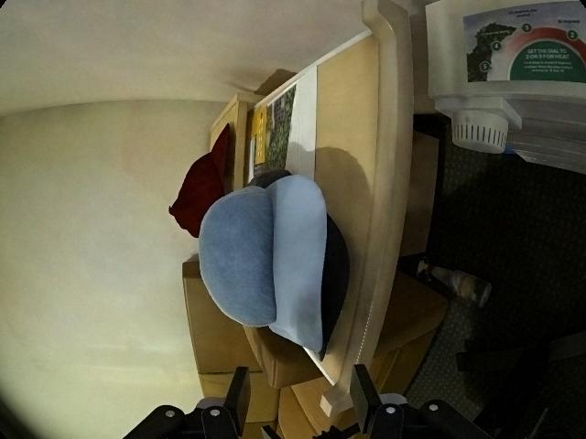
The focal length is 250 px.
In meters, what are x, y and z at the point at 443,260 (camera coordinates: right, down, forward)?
(0.553, 0.150, 0.791)

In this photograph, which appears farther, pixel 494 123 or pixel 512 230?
pixel 512 230

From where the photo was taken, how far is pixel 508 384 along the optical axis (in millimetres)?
308

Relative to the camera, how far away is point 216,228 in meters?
0.229

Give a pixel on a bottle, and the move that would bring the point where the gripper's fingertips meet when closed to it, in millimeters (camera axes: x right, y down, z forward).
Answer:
(474,289), offset (569, 130, 494)

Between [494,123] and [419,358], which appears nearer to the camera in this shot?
[494,123]

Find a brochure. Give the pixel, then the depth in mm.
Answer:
(287,139), 318 mm

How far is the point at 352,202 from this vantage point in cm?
20.1

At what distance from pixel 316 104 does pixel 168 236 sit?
3.017 ft

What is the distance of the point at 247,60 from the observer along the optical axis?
457 millimetres

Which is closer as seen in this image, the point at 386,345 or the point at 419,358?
the point at 386,345

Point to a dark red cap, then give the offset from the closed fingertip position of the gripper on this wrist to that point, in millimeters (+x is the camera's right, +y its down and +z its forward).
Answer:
(211, 169), offset (-165, -190, 345)

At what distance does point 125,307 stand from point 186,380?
0.615 m

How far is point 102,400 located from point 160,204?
1412 millimetres

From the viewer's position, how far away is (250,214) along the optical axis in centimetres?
22.6

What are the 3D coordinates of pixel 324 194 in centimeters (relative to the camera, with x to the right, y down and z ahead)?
(3.1, -2.5, 24.2)

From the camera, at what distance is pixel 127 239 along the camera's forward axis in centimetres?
88.3

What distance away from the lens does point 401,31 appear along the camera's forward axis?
0.137m

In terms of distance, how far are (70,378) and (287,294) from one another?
5.703 feet

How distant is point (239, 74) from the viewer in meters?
0.555
